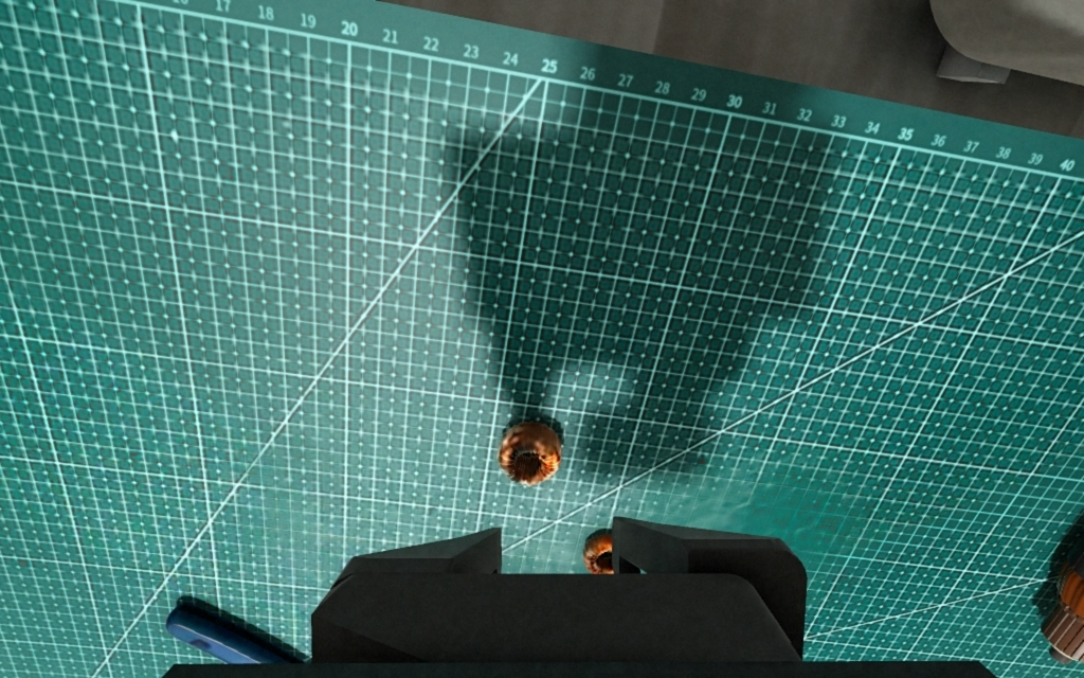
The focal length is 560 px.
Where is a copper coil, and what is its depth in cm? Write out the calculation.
Pixel: (543, 438)
Edge pixels: (522, 485), (536, 422)
Apparent size = √((536 − 522)² + (485 − 422)²) = 65 px
Physical size ≈ 2.2 cm
Distance = focal length × physical size ÷ apparent size = 560 × 2.2 ÷ 65 = 19.0 cm
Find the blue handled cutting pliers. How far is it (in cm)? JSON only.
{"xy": [201, 629], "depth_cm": 22.3}
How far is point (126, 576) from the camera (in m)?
0.222
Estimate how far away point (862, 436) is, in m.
0.198
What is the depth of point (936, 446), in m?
0.200
